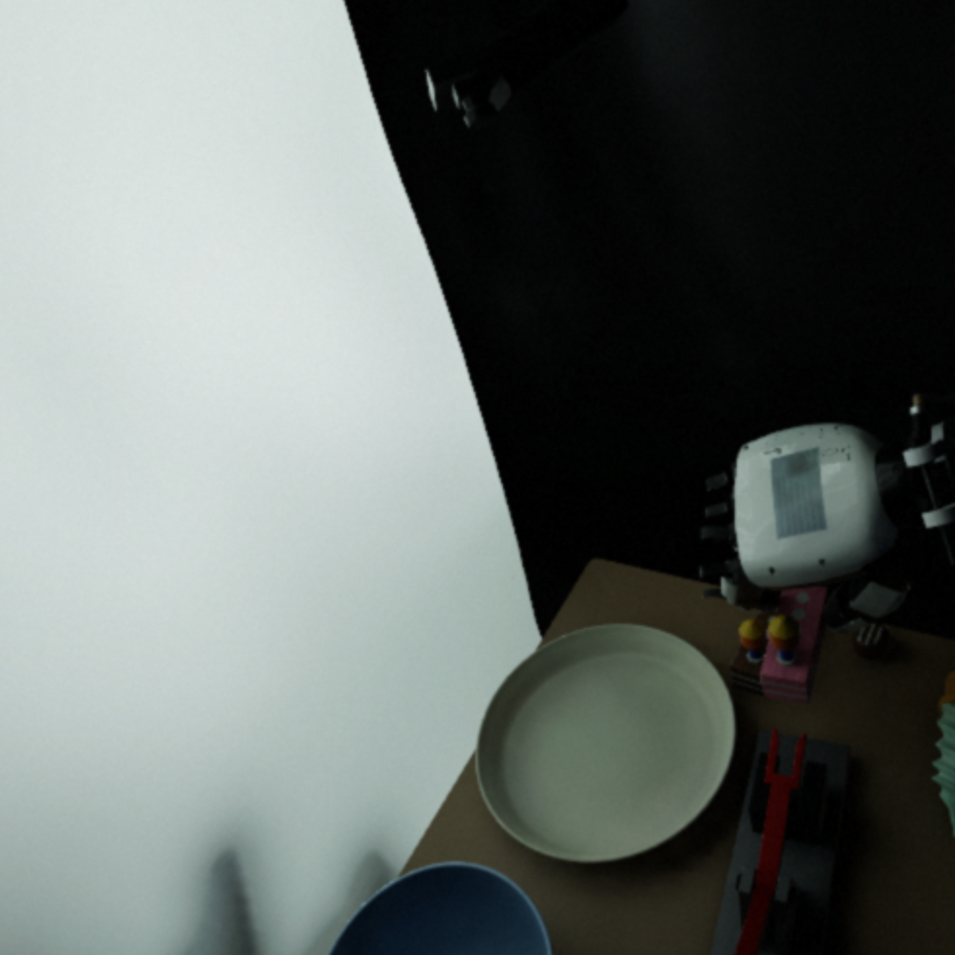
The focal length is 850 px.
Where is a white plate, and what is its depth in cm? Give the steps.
Position in the image: (562, 724)
Edge pixels: (512, 836), (698, 651)
Apparent size = √((698 - 512)² + (836 - 651)²) = 262 px
Real size ≈ 19.8 cm
Depth = focal length × real size / apparent size = 850 × 19.8 / 262 = 64.2 cm
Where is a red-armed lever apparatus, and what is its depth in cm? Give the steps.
Position in the image: (778, 946)
Edge pixels: (715, 932), (822, 948)
Apparent size = √((822 - 715)² + (948 - 932)²) = 108 px
Real size ≈ 6.5 cm
Depth = focal length × real size / apparent size = 850 × 6.5 / 108 = 51.2 cm
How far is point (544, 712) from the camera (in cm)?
68.4
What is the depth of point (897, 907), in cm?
53.3
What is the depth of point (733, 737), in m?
0.606
